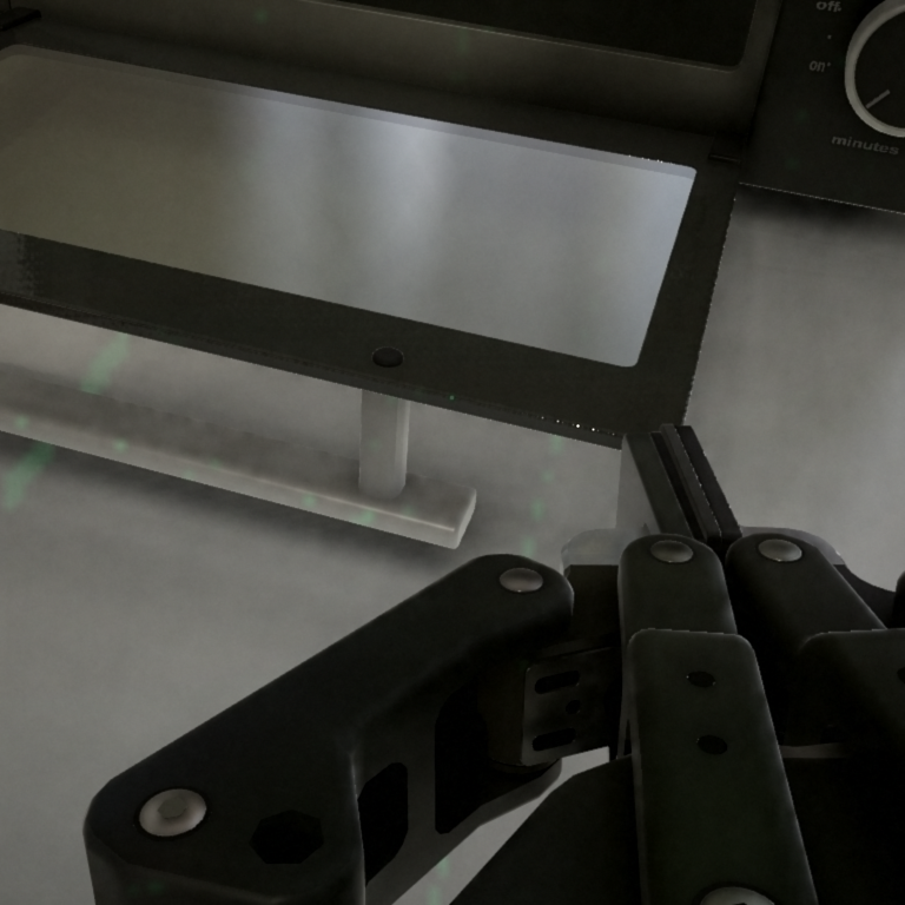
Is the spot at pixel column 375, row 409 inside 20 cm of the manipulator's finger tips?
yes
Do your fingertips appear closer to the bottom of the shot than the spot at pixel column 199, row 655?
No.
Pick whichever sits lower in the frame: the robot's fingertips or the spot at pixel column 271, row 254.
The robot's fingertips are lower in the frame.
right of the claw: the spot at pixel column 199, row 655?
no
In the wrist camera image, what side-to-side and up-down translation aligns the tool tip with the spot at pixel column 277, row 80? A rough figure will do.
Just 9 cm left and 4 cm up.
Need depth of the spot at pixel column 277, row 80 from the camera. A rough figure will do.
Roughly 36 cm from the viewpoint.
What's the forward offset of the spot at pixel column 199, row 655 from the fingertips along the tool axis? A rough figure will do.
Still 4 cm.
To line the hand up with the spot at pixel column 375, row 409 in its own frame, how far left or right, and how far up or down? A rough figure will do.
It's 5 cm left and 1 cm down in the gripper's frame.
